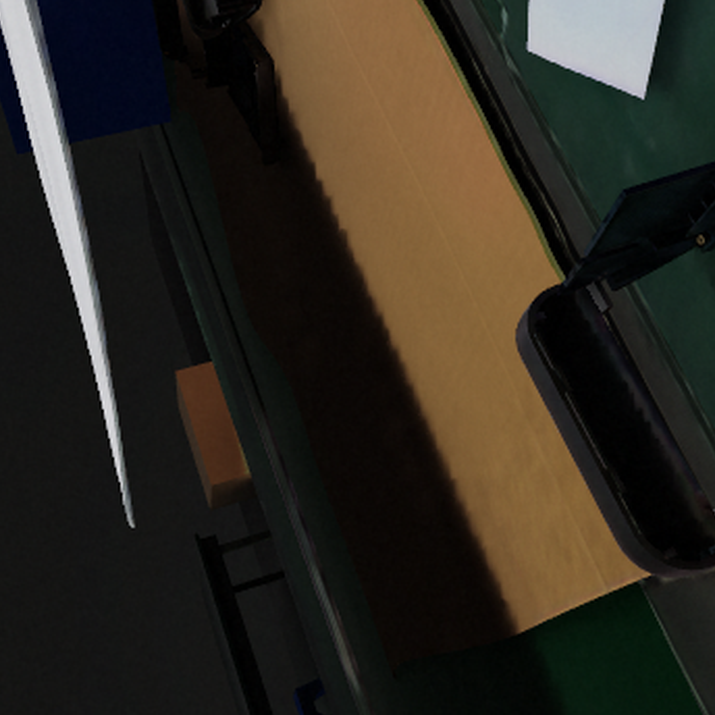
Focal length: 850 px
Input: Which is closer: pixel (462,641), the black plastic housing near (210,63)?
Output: pixel (462,641)
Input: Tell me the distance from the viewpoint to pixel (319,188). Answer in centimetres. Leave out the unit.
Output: 59.2
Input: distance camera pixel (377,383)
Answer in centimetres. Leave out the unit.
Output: 59.3
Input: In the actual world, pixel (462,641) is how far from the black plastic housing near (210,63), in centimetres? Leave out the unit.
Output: 51.0
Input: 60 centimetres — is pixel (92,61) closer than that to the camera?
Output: No
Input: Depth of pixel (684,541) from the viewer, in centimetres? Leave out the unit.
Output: 19.9
